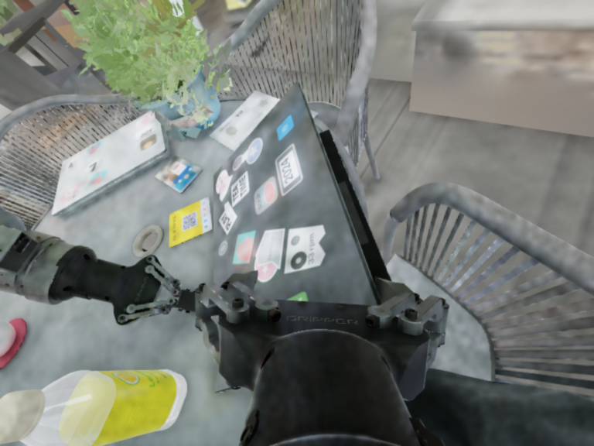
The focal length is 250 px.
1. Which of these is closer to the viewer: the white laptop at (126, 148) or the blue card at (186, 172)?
blue card
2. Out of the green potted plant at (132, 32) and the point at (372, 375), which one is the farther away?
green potted plant at (132, 32)
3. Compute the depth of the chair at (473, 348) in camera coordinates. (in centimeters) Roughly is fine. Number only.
52
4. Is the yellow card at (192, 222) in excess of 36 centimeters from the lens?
yes
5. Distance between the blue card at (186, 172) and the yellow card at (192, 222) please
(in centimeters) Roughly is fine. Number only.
14
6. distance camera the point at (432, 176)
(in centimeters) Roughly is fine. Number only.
120
